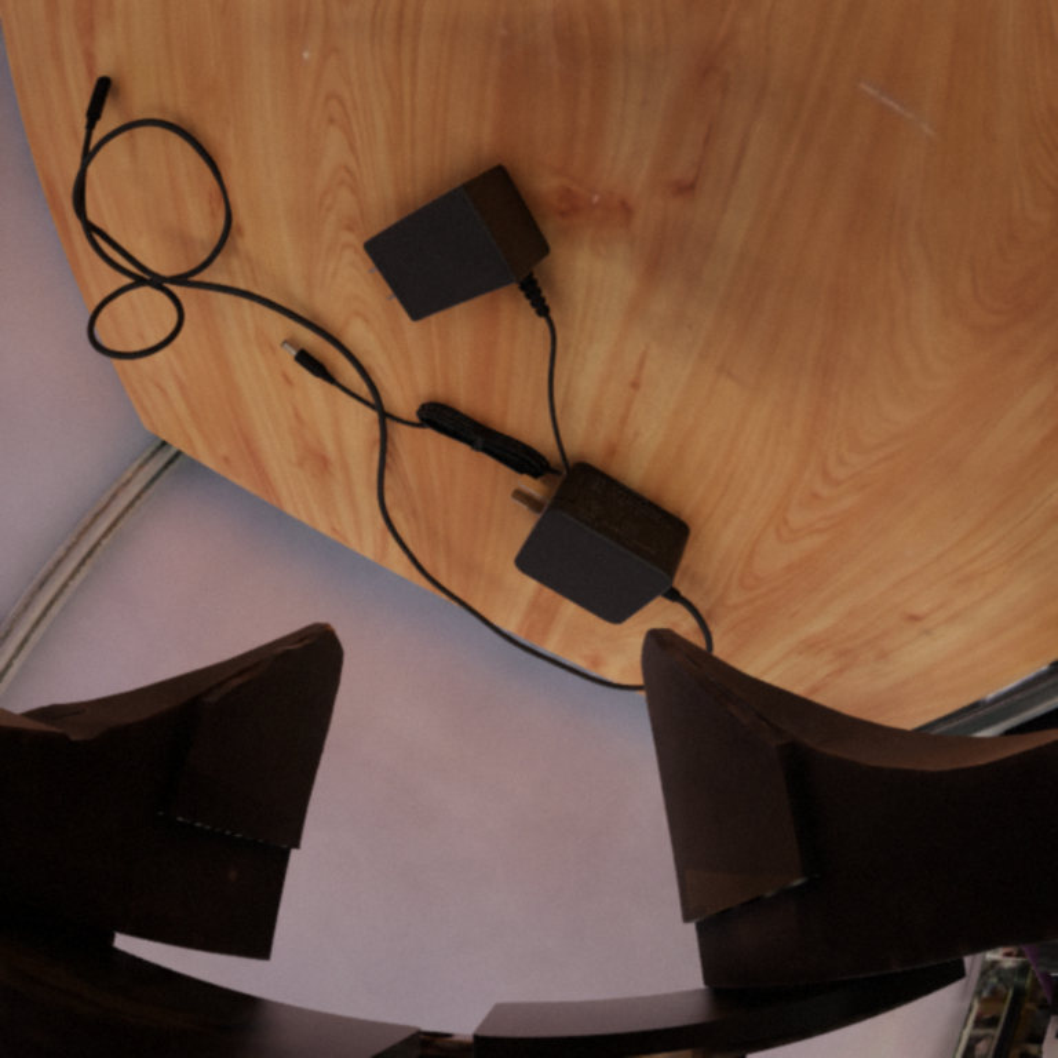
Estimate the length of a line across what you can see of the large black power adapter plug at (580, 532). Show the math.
True size: about 9.2 cm
Endpoints: (512, 492), (680, 592)
Apparent size = sqrt((680 - 512)^2 + (592 - 492)^2) = 196 px
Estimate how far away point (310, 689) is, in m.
0.106
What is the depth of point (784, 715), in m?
0.066
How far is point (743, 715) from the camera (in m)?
0.070
